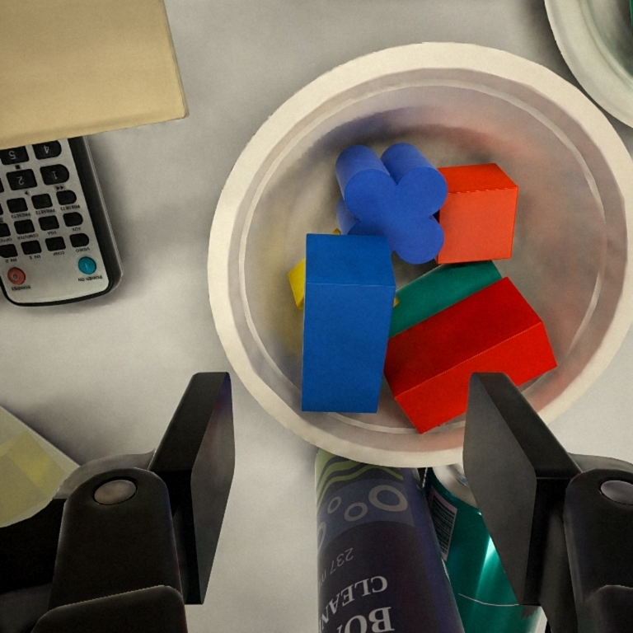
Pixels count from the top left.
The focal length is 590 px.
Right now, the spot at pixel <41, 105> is 8.7 cm from the gripper tips.
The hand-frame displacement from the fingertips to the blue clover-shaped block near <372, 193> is 1.3 cm right, 3.2 cm up and 10.2 cm forward.
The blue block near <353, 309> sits 19.2 cm from the camera.
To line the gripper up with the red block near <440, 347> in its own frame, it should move 4.1 cm right and 2.5 cm down.
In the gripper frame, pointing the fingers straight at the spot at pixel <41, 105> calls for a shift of 6.2 cm left and 5.8 cm up.
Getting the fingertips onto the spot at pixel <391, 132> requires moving 2.4 cm right, 5.2 cm up and 14.5 cm forward.
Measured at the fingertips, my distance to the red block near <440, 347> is 11.4 cm.
